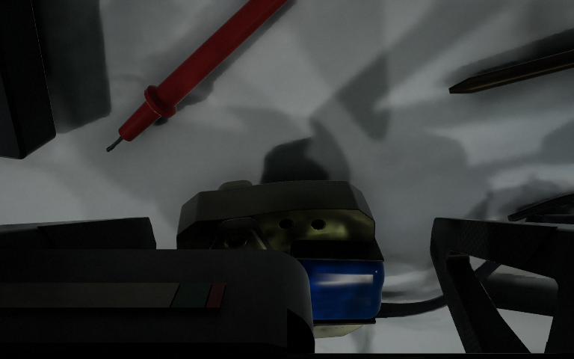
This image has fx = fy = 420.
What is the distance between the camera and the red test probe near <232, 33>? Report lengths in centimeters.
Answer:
Around 14.0 centimeters.
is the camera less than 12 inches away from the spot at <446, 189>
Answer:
yes
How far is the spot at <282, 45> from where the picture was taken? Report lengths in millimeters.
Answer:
The depth is 150 millimeters.
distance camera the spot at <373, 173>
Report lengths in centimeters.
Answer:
That's 17.1 centimeters.
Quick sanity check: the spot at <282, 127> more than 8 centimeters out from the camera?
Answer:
yes
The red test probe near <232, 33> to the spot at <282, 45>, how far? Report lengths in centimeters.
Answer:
I get 1.9 centimeters.
